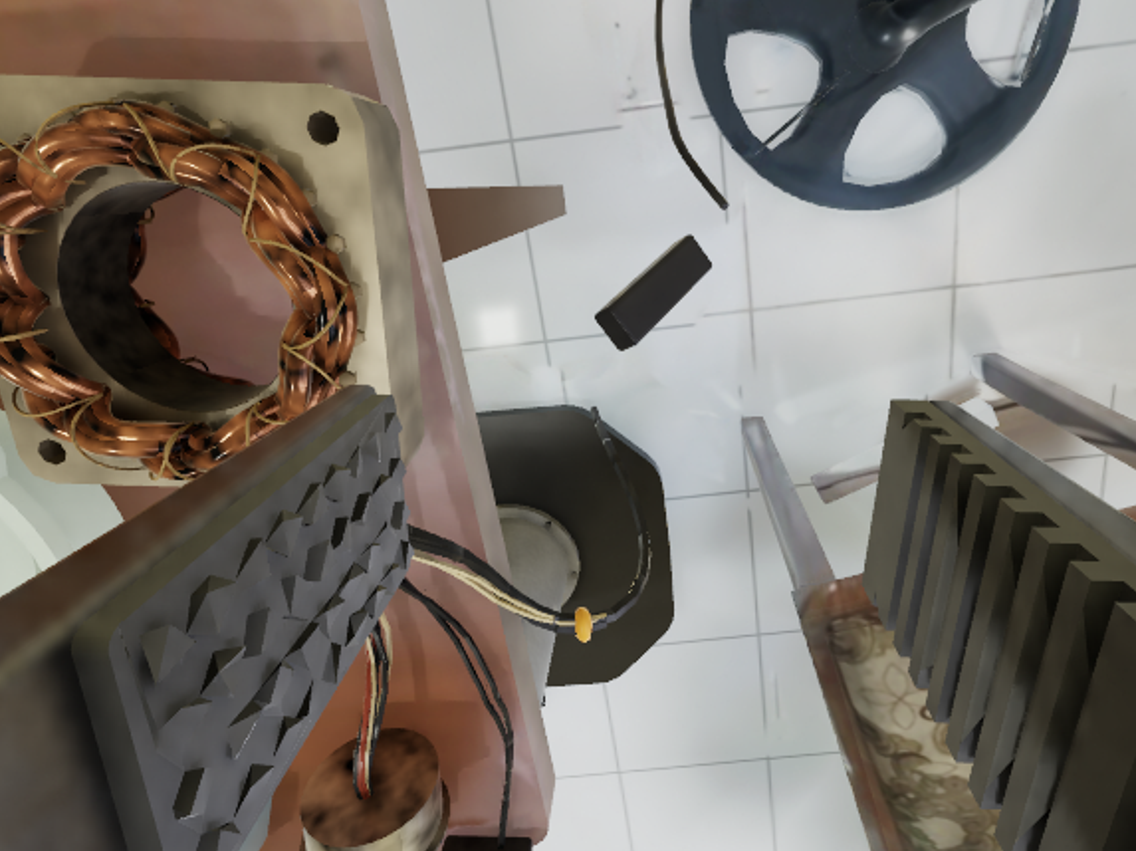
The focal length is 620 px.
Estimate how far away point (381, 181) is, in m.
0.141
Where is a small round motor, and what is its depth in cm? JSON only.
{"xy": [391, 834], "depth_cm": 18.7}
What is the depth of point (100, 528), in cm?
17.7
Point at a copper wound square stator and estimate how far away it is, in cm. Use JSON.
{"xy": [60, 302], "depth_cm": 14.4}
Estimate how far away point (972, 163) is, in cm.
82.4
